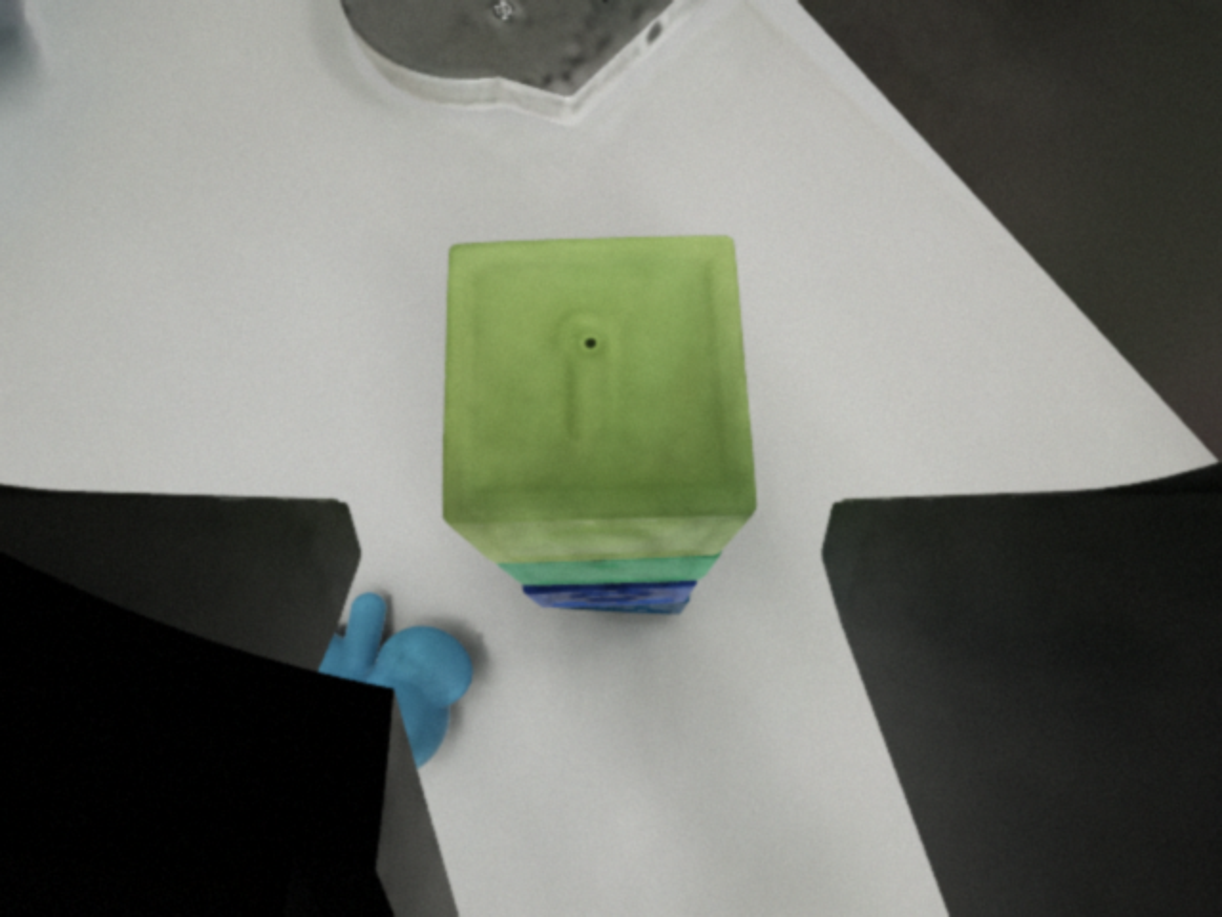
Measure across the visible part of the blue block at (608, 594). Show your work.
Physical size ≈ 5.2 cm
Edges: (529, 596), (690, 592)
Apparent size = √((690 - 529)² + (596 - 592)²) = 161 px
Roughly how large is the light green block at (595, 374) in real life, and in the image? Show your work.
Physical size ≈ 6.5 cm
Edges: (591, 239), (601, 559)
Apparent size = √((601 - 591)² + (559 - 239)²) = 320 px
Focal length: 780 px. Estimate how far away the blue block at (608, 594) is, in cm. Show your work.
Depth = focal length × physical size / apparent size = 780 × 5.2 / 161 = 25.2 cm
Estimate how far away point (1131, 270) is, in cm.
117.9
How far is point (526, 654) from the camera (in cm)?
33.5
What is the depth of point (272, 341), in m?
0.375
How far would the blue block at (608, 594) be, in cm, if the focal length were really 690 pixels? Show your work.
Depth = focal length × physical size / apparent size = 690 × 5.2 / 161 = 22.3 cm
